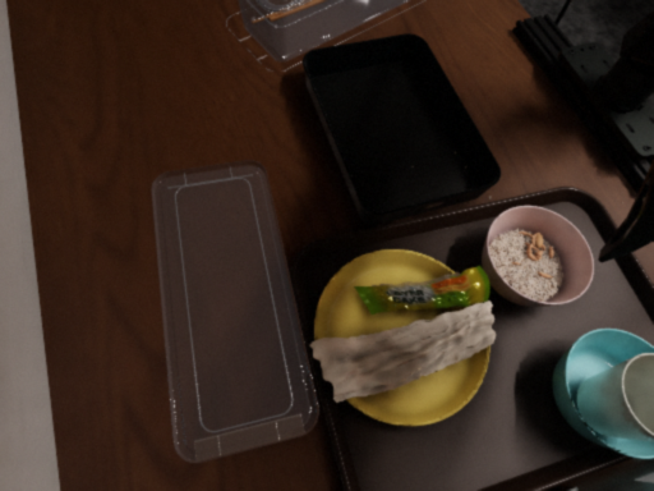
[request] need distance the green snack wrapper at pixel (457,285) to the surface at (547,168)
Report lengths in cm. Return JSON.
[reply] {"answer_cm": 25.2}
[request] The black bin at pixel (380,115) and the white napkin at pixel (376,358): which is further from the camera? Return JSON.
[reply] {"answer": "black bin"}
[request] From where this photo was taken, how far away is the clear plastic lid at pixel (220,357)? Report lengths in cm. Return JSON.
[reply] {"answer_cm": 44.1}
